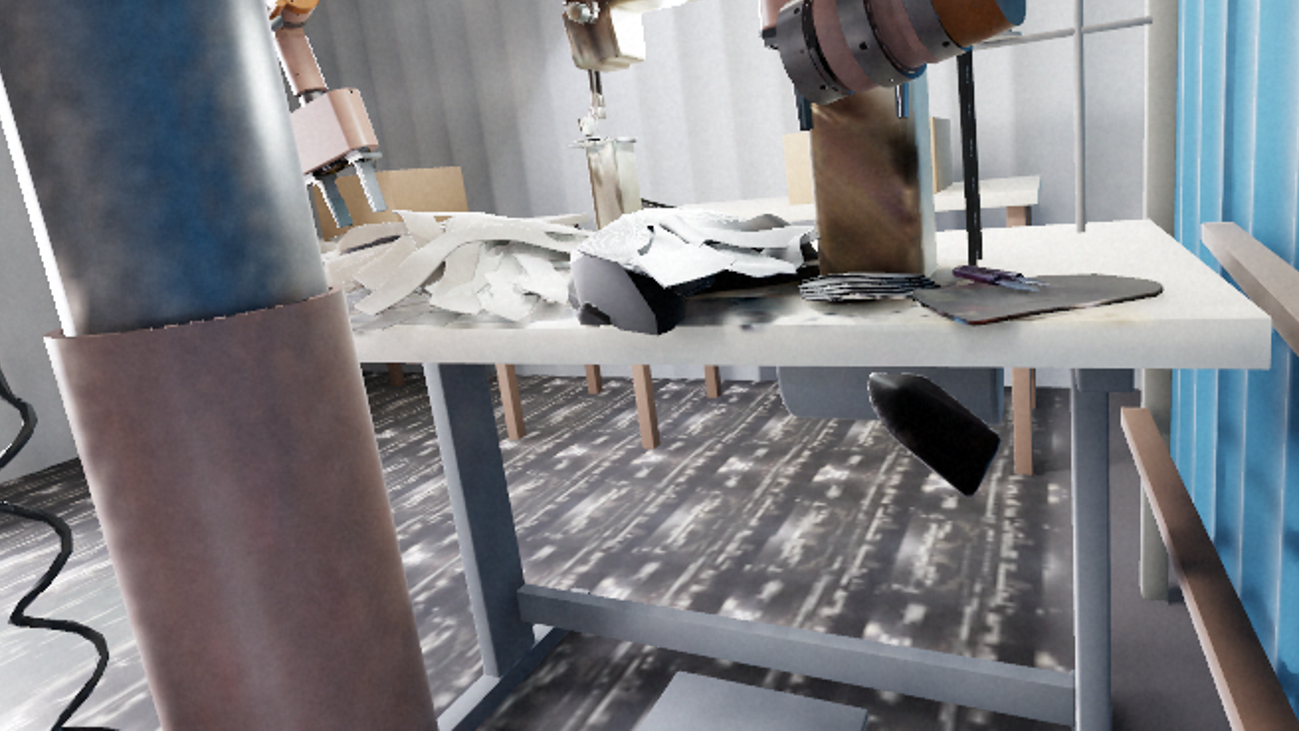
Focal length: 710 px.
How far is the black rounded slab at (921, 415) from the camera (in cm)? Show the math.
Actual span ≈ 11.7 cm
Edge pixels: (870, 374), (987, 470)
Apparent span = √((987 − 870)² + (470 − 374)²) = 151 px
Distance from the camera = focal length × actual span ÷ apparent span = 710 × 11.7 ÷ 151 = 55.0 cm
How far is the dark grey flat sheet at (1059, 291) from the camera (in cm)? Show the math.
Actual span ≈ 19.2 cm
Edge pixels: (926, 310), (1152, 279)
Apparent span = √((1152 − 926)² + (310 − 279)²) = 228 px
Distance from the camera = focal length × actual span ÷ apparent span = 710 × 19.2 ÷ 228 = 59.8 cm
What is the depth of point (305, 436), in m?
0.503
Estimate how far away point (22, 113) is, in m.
0.428
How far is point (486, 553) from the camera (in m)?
1.229
